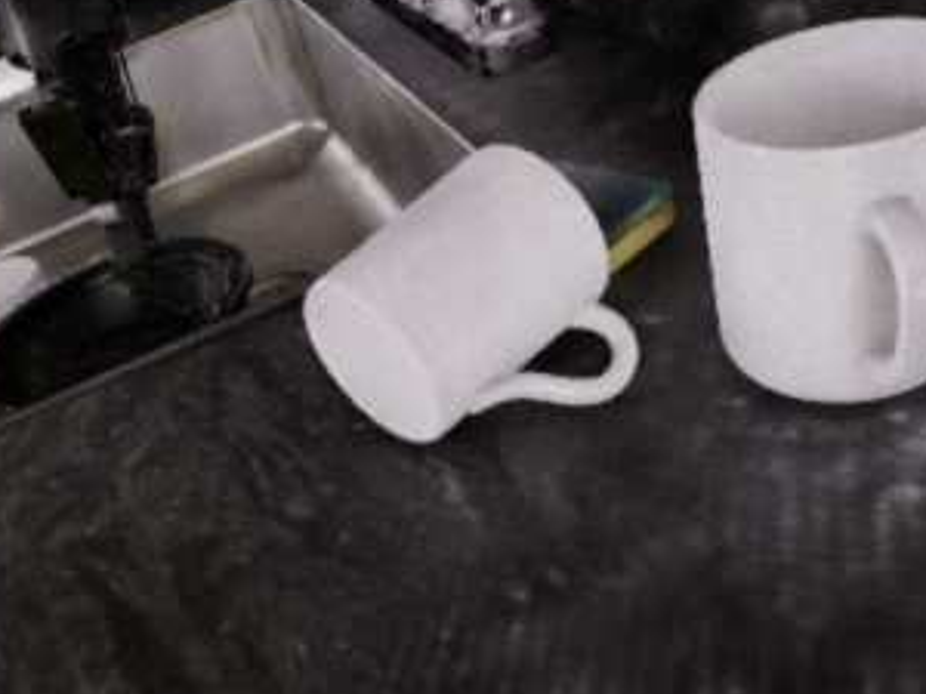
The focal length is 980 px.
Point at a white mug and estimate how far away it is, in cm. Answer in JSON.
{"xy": [902, 152], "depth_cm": 24.0}
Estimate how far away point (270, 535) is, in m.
0.336
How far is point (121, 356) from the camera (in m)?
0.607
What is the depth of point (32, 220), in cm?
90.9
